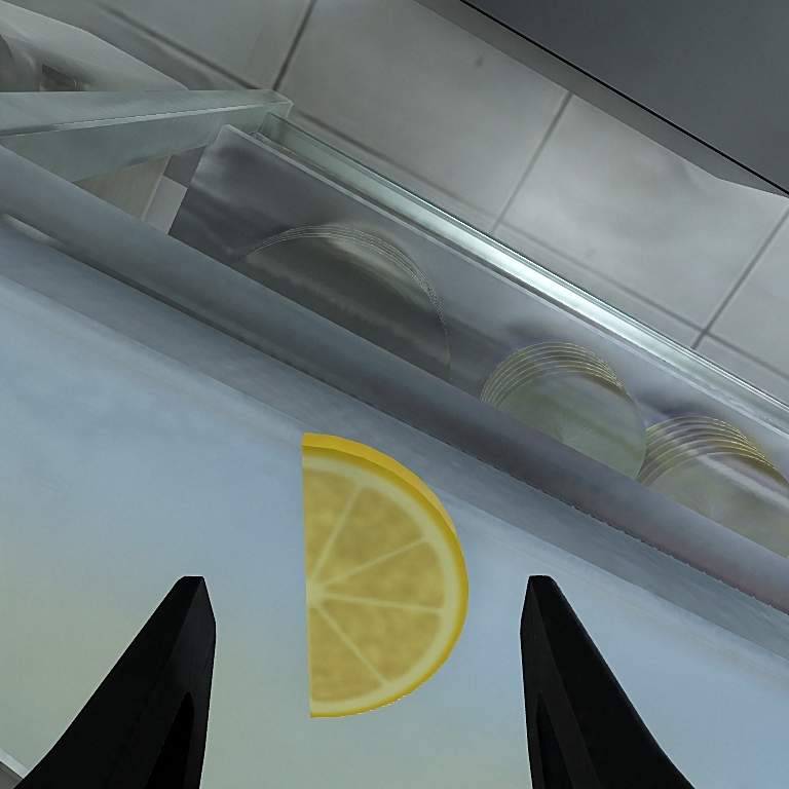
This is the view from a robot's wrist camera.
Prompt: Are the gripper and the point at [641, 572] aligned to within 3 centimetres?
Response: No.

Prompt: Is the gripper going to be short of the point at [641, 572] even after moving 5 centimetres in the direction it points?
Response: No.

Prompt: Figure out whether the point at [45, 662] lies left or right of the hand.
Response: Left.

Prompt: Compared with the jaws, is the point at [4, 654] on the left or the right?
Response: Left.

